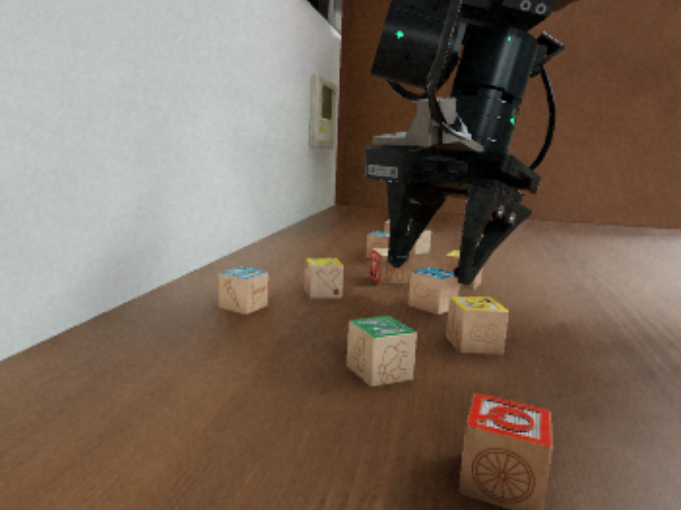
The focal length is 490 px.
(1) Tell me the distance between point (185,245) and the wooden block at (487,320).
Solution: 29.4 cm.
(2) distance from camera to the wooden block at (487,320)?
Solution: 33.3 cm.
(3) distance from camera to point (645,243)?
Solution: 81.7 cm.
